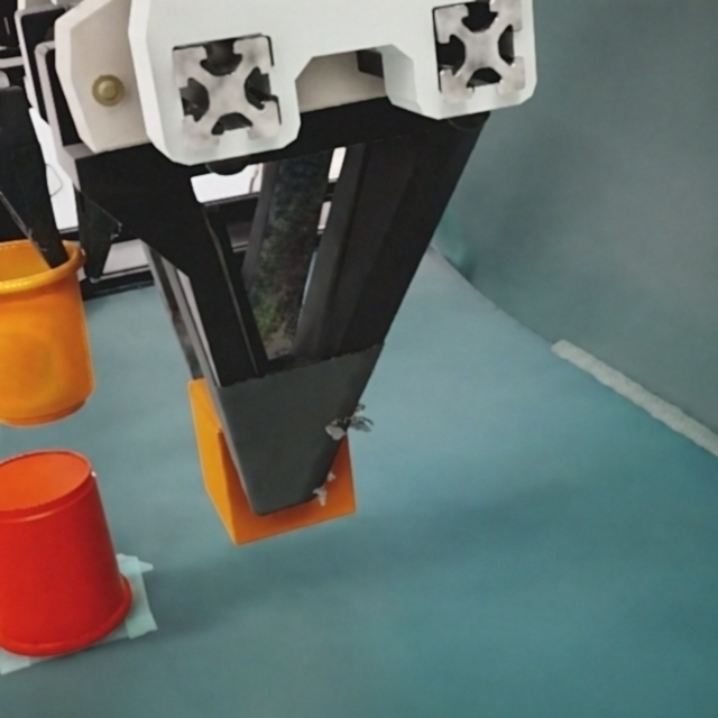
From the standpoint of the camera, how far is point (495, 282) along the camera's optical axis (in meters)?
0.80

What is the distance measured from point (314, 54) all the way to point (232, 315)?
0.06m

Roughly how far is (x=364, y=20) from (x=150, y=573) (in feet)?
1.43

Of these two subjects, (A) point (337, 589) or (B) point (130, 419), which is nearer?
(A) point (337, 589)

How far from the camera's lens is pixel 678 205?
644 mm

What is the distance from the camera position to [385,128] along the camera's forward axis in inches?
6.35

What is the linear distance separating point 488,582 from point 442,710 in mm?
83

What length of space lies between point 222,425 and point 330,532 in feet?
1.17

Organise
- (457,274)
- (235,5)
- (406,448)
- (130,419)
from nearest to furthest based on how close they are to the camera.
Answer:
1. (235,5)
2. (406,448)
3. (130,419)
4. (457,274)

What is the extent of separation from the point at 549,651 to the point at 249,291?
274 millimetres

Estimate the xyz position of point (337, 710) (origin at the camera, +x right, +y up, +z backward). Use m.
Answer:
(-0.008, -0.133, -0.426)

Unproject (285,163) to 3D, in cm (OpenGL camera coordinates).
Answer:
(-1.4, 3.8, -21.9)

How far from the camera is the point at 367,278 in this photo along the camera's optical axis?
17.8cm

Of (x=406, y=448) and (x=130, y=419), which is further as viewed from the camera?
(x=130, y=419)

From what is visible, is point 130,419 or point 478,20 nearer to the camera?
point 478,20

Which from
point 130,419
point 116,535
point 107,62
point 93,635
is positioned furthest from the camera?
point 130,419

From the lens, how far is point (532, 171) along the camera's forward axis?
30.63 inches

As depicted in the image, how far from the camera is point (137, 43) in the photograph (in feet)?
0.39

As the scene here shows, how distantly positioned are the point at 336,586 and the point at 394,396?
0.19m

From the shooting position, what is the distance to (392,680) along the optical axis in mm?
439

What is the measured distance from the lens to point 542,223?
765 mm

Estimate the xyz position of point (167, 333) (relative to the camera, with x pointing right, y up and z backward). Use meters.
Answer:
(-0.138, 0.018, -0.810)

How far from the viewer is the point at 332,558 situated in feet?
1.71
